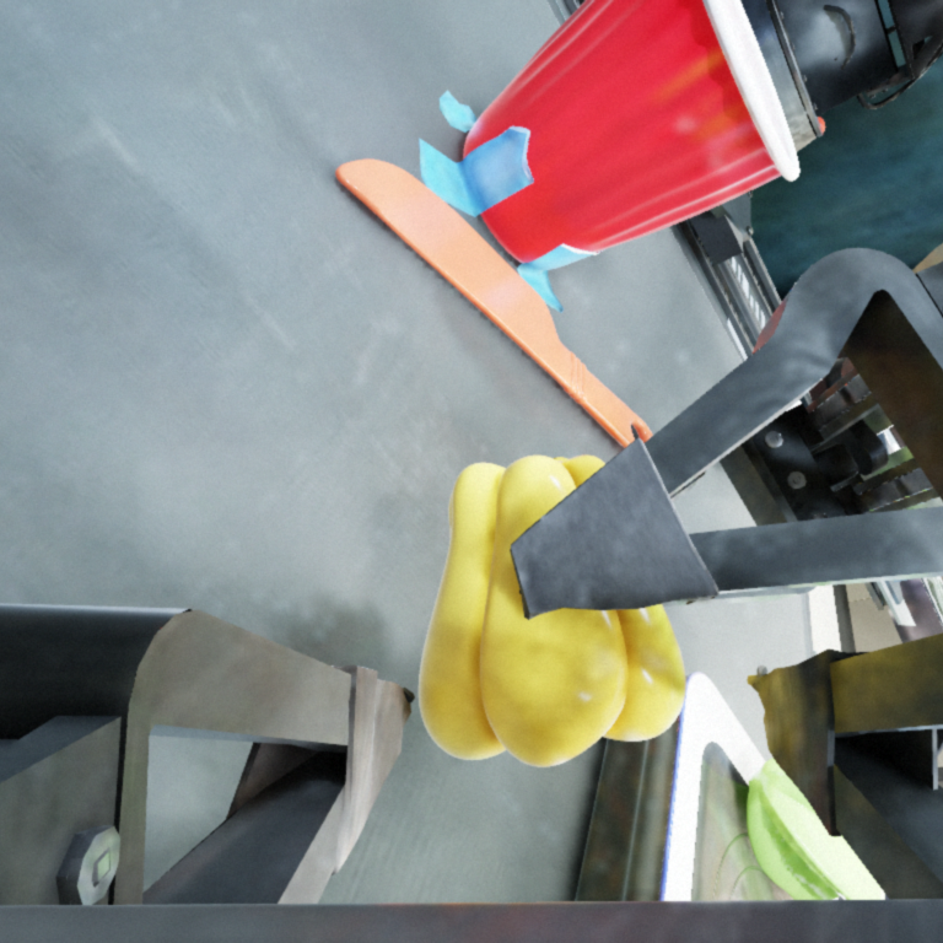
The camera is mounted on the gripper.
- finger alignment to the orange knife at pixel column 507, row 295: left: 0.02m, up: 0.11m
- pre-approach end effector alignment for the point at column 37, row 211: left: 0.10m, up: 0.09m
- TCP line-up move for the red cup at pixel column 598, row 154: right: 0.02m, up: 0.15m
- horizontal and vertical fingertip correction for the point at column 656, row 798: right: 0.03m, down: 0.05m
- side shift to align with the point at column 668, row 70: right: 0.04m
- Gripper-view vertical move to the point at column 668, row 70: up
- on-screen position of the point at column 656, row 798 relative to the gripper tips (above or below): below
